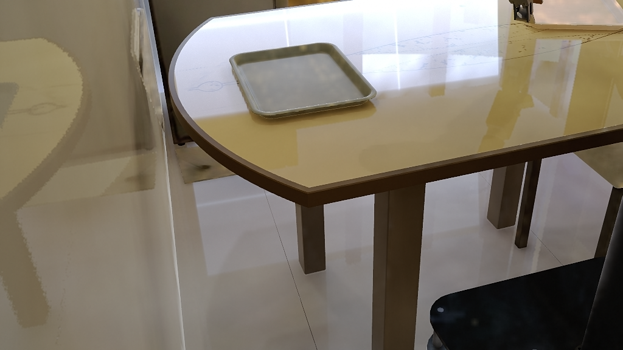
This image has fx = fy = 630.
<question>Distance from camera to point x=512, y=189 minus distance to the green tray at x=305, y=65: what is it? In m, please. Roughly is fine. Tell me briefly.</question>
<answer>0.7 metres.</answer>
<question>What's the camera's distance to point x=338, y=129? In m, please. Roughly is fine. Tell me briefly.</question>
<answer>1.0 metres from the camera.</answer>
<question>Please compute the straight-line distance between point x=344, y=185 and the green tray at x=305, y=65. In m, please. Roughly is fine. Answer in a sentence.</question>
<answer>That's roughly 0.5 metres.</answer>
